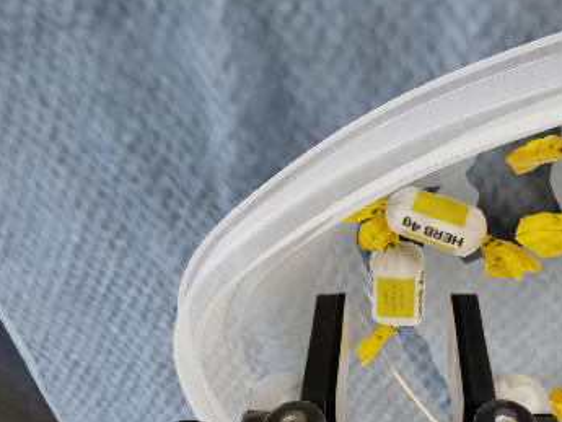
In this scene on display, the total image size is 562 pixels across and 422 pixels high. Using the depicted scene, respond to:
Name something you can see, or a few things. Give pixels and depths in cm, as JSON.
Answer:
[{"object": "wrapped candy", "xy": [404, 289], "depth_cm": 16.8}]

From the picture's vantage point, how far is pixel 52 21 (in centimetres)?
17.6

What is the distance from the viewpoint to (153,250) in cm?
21.1

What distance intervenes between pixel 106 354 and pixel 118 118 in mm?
100

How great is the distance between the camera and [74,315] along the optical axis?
0.239 meters

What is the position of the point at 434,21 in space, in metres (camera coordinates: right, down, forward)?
(0.035, -0.043, 0.143)

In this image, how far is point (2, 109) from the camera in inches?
7.87

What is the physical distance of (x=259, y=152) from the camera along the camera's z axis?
0.174 metres

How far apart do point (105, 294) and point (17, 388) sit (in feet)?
0.283

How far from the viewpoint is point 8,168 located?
0.214m

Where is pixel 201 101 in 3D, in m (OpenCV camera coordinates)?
(-0.020, -0.028, 0.174)

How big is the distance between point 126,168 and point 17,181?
4.2 cm

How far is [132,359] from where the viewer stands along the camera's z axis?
0.794 feet

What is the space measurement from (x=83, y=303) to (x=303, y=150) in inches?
4.26

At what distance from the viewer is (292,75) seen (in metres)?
0.163

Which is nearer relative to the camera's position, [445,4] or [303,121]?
[445,4]
